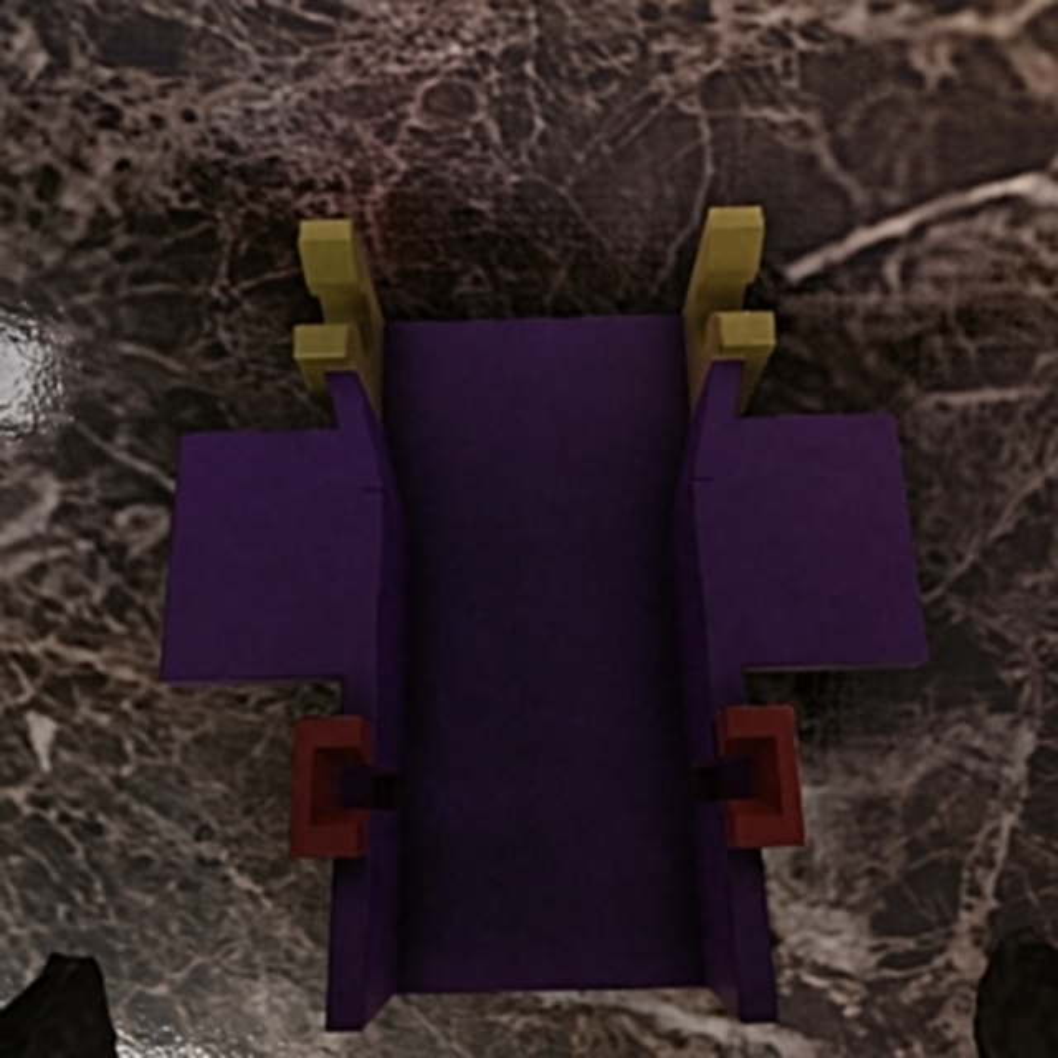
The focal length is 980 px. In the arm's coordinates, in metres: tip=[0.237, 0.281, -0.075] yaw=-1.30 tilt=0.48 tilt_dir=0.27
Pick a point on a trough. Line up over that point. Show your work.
Trough: at (615, 582)
Spot straight below the gripper: (541, 892)
Gap right in the image ≈ 0.011 m
Gap up in the image ≈ 0.037 m
Image right, in the arm's axes = (cos(yaw), sin(yaw)) = (cos(-1.30), sin(-1.30)) = (0.267, -0.964)
Image up, in the arm's axes = (-sin(yaw), cos(yaw)) = (0.964, 0.267)
Move = gap right * image right + gap up * image up = 0.011 * (0.267, -0.964) + 0.037 * (0.964, 0.267) = (0.039, -0.001) m
Target = tip + move = (0.237, 0.281) + (0.039, -0.001) = (0.276, 0.280) m
Length of the move = sqrt(0.039^2 + (-0.001)^2) = 0.039 m
Lined up to begin with (within 0.02 m)? 0.039 >= 0.02, so no
